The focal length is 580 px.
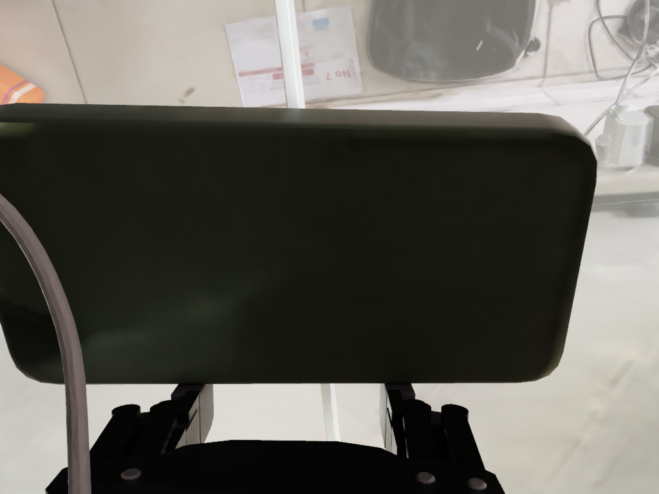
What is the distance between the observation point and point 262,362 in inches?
6.65

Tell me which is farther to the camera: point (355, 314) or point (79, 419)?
point (355, 314)

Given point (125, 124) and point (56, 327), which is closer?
point (56, 327)

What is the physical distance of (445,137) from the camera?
0.439 feet

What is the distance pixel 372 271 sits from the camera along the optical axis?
0.152m

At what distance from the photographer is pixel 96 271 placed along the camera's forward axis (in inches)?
6.01

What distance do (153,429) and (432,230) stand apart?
86 mm

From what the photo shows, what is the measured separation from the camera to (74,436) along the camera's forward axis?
8.9 cm

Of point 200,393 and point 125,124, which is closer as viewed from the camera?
point 125,124

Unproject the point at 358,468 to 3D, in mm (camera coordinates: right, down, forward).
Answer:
(6, 47, 122)

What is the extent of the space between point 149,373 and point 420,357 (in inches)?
3.13

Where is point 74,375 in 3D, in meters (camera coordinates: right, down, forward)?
(-0.041, 0.021, 0.093)

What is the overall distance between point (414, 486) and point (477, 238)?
0.205 feet

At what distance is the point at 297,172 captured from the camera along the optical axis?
13.8 centimetres

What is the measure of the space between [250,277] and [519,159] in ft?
0.240

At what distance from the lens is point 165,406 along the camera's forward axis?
160mm

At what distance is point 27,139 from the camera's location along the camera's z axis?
134 millimetres
